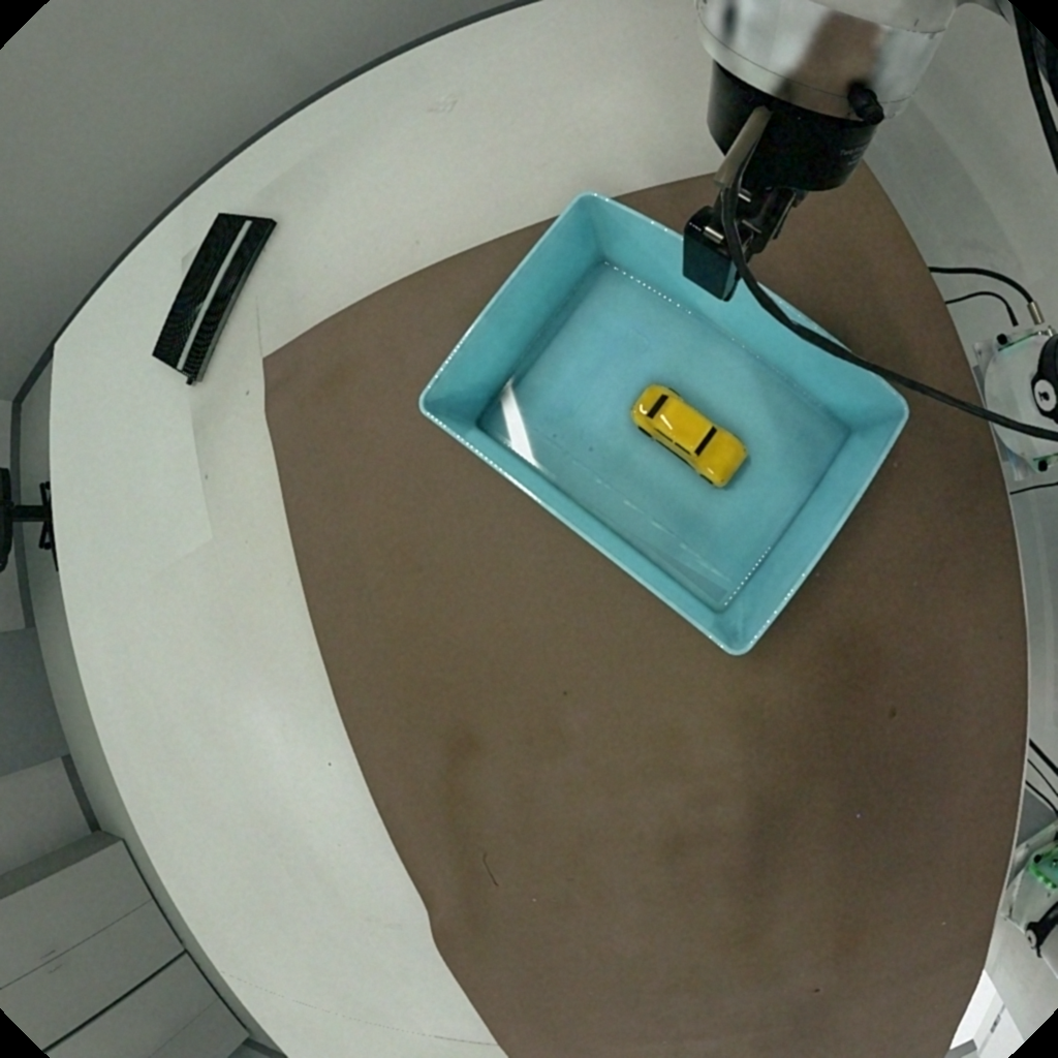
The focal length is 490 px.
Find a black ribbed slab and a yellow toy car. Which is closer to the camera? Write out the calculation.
Black ribbed slab: at (235, 248), depth ≈ 55.2 cm
Yellow toy car: at (699, 448), depth ≈ 39.1 cm
Depths: 39.1 < 55.2
Closer: yellow toy car
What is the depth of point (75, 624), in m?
0.714
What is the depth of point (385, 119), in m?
0.510
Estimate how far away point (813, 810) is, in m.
0.394
